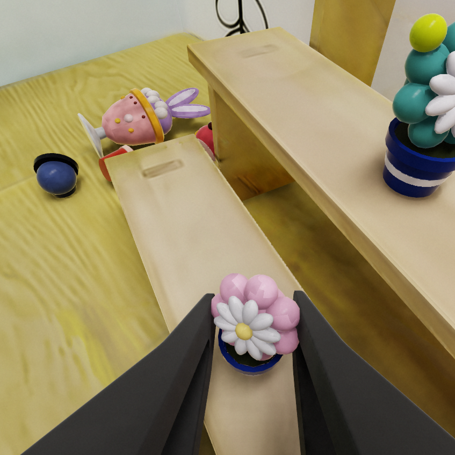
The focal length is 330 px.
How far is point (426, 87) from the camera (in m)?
0.085
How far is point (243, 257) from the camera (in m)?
0.163
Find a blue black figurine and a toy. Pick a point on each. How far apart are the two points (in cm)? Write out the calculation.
Blue black figurine: at (56, 172), depth ≈ 23.8 cm
Toy: at (242, 303), depth ≈ 9.6 cm
Difference in the image plane ≈ 15.3 cm
Depth difference = 23.8 − 9.6 = 14.2 cm
Straight-line distance = √(difference in the image plane² + depth difference²) = √(15.3² + 14.2²) = 20.9 cm
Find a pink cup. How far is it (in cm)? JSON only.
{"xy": [127, 122], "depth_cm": 26.6}
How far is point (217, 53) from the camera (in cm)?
17.8
